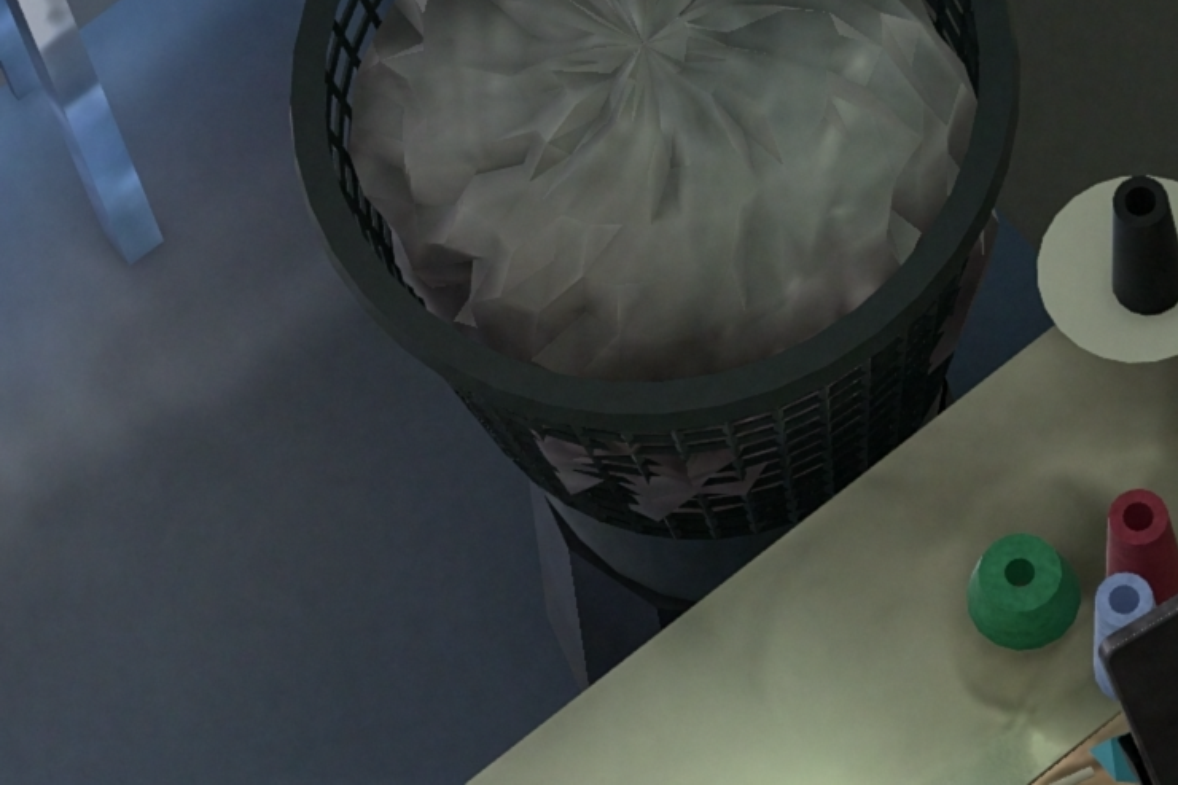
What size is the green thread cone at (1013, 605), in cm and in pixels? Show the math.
Actual span ≈ 6.9 cm
Endpoints: (988, 638), (1058, 550)
Span in pixels = sqrt((1058 - 988)^2 + (638 - 550)^2) = 112 px
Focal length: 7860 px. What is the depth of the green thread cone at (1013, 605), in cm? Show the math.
Distance = focal length * actual span / span in pixels = 7860 * 6.9 / 112 = 484.2 cm
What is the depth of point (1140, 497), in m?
4.508
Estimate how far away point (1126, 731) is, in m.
4.357
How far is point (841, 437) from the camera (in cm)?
476.4
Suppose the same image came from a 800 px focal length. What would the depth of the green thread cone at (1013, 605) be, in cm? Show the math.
Distance = focal length * actual span / span in pixels = 800 * 6.9 / 112 = 49.3 cm
